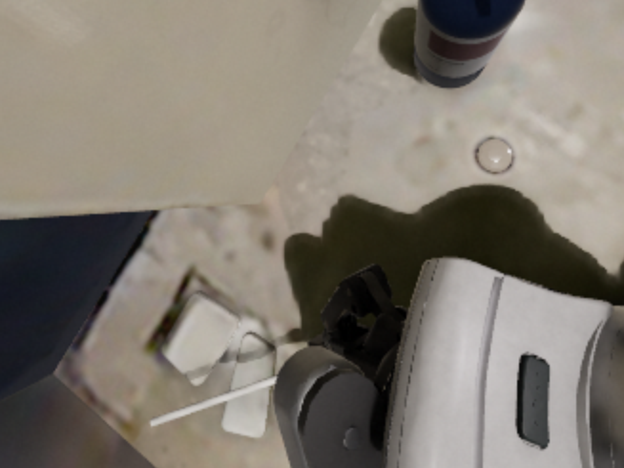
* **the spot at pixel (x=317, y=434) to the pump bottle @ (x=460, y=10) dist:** 22 cm
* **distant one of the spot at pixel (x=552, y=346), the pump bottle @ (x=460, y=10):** The pump bottle @ (x=460, y=10)
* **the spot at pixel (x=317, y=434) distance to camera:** 12 cm
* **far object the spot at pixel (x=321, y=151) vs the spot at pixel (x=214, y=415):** The spot at pixel (x=214, y=415)
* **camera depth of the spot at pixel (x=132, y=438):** 45 cm
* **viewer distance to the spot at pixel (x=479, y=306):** 11 cm
